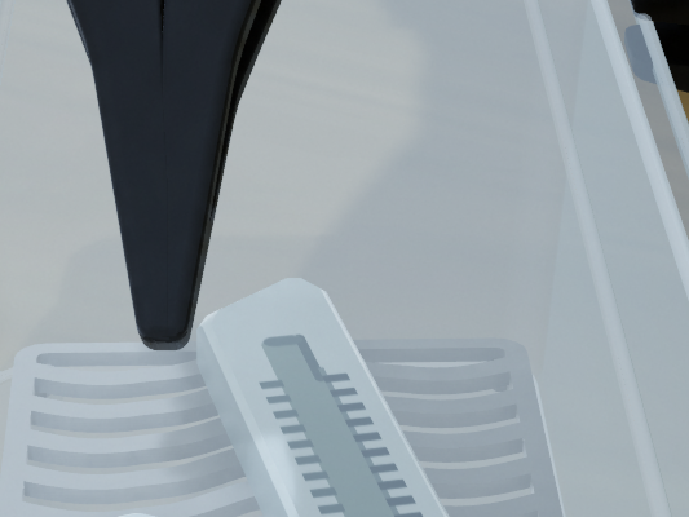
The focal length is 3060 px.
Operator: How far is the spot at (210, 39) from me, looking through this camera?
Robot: 13.0 inches
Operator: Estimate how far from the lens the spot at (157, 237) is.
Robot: 13.2 inches
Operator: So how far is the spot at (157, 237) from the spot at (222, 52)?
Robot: 0.9 inches
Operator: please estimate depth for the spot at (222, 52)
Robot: 13.0 inches
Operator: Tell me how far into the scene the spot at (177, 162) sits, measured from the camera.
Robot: 13.1 inches
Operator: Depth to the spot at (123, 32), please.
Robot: 13.0 inches
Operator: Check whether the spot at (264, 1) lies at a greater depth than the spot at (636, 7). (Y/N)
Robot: N
